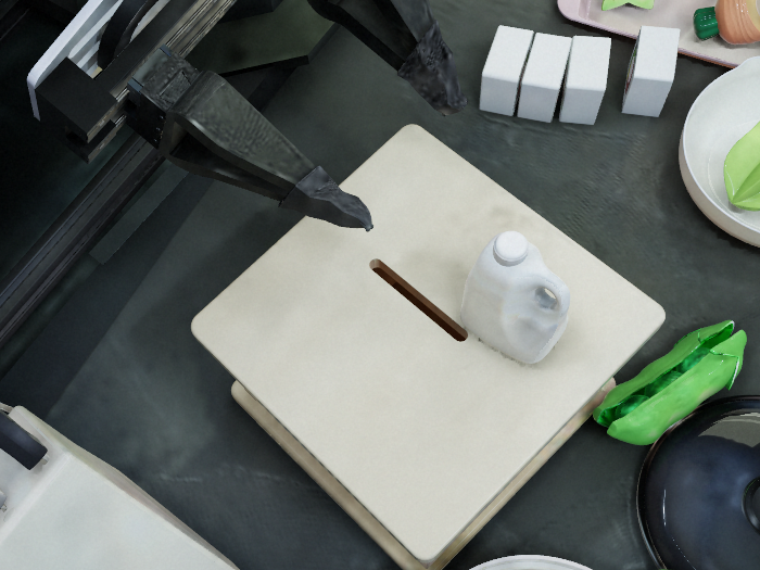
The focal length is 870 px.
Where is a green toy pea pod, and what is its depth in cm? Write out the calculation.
Location: (687, 384)
Edges: (614, 438), (744, 346)
Size in the image = sqrt((744 - 614)**2 + (438 - 346)**2) = 159 px
True size ~ 8.3 cm
Distance = focal length * true size / size in the image = 870 * 8.3 / 159 = 45.4 cm
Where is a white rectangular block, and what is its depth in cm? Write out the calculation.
Location: (583, 78)
Edges: (579, 123), (592, 37)
Size in the image = sqrt((592 - 579)**2 + (123 - 37)**2) = 87 px
True size ~ 5.0 cm
Distance = focal length * true size / size in the image = 870 * 5.0 / 87 = 50.0 cm
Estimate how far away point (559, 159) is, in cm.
52.3
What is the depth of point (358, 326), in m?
0.39
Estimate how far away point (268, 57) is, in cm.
54.1
